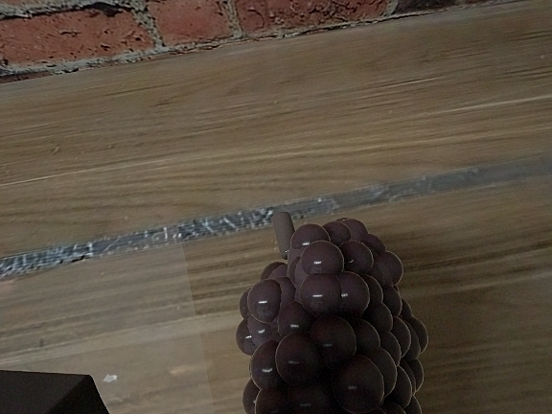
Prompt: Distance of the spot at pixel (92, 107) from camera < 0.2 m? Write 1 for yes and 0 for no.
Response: 0

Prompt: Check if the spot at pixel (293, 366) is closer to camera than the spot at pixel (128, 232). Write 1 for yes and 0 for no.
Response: 1

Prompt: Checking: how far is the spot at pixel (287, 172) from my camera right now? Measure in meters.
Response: 0.295

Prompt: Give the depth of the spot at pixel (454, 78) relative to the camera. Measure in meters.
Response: 0.325

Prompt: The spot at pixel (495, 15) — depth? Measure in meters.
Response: 0.368

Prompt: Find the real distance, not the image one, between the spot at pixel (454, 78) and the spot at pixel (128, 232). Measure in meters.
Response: 0.370

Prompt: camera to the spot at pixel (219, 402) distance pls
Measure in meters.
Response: 0.211

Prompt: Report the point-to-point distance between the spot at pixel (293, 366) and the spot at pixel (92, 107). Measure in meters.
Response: 0.390

